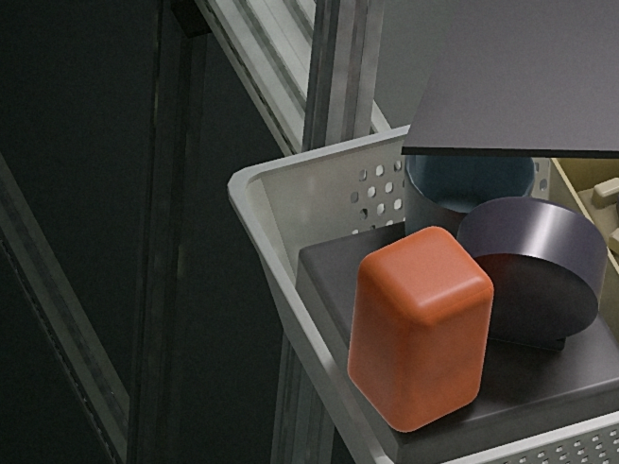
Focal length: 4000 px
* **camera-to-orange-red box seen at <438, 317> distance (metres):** 2.15
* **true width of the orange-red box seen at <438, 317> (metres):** 0.07
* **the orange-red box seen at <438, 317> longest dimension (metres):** 0.12
